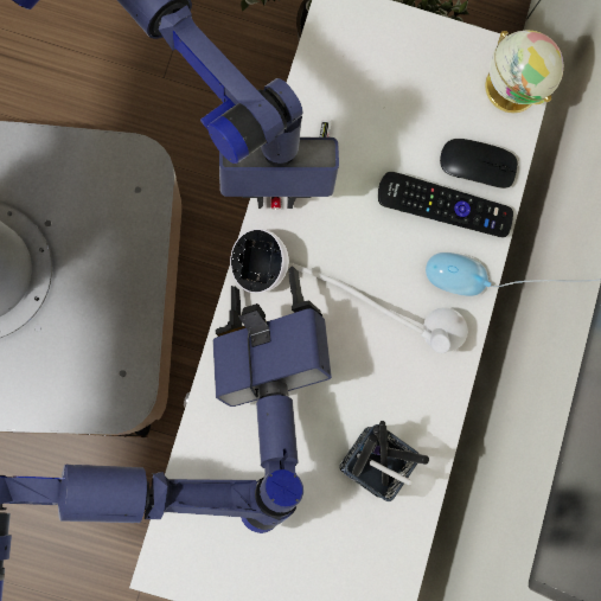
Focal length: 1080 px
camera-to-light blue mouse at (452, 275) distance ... 1.48 metres
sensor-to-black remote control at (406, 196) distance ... 1.50 metres
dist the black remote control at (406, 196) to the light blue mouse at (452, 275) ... 0.13 metres
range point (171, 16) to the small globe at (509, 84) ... 0.49 metres
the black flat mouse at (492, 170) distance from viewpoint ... 1.52 metres
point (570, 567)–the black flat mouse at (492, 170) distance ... 0.72 metres
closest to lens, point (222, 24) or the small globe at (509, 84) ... The small globe at (509, 84)
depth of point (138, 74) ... 2.31 metres
